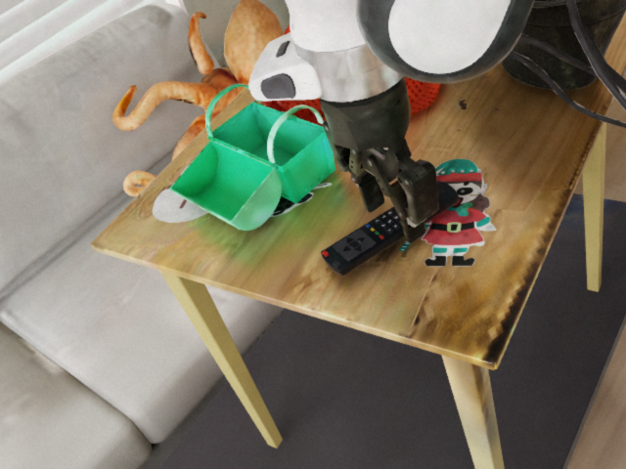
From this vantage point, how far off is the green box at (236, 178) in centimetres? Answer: 80.7
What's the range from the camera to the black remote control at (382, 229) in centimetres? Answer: 67.8
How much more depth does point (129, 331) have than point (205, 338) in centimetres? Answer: 49.0
